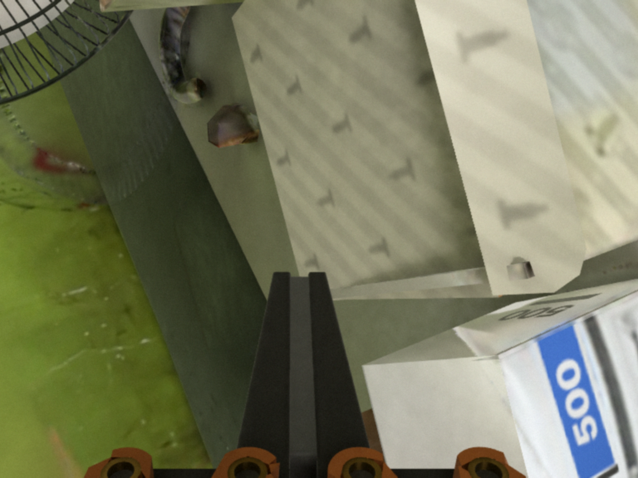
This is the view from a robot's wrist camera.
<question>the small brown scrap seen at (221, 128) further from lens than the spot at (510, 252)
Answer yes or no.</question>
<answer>yes</answer>
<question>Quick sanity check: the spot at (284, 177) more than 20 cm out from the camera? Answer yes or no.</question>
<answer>yes</answer>
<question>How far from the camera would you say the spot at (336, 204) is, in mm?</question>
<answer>Its depth is about 231 mm.</answer>
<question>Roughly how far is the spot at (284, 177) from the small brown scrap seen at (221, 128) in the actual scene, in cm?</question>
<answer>Approximately 22.0 cm.</answer>
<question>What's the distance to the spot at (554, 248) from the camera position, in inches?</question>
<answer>I'd estimate 6.1 in.</answer>
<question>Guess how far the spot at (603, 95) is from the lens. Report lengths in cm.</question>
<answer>About 18.0 cm from the camera.</answer>
